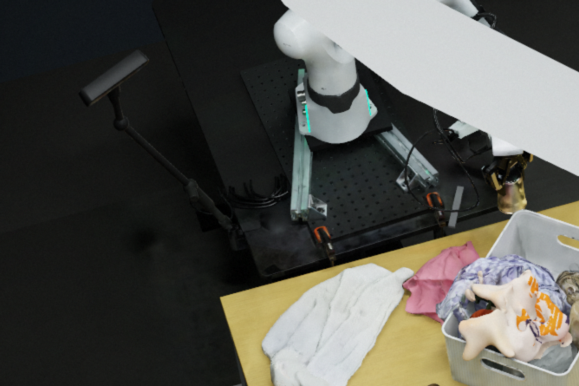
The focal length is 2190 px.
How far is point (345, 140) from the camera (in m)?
5.030
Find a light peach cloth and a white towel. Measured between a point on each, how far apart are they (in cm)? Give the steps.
Light peach cloth: pixel (515, 311), depth: about 450.5 cm
White towel: pixel (316, 354), depth: about 469.1 cm
Offset across the image: about 41.9 cm
Depth offset = 469.1 - 450.5 = 18.6 cm
Straight-line distance = sqrt(offset across the image^2 + depth offset^2) = sqrt(41.9^2 + 18.6^2) = 45.8 cm
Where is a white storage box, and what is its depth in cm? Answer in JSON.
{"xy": [541, 232], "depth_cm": 473.6}
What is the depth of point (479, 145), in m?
5.055
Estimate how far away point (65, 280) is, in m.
5.918
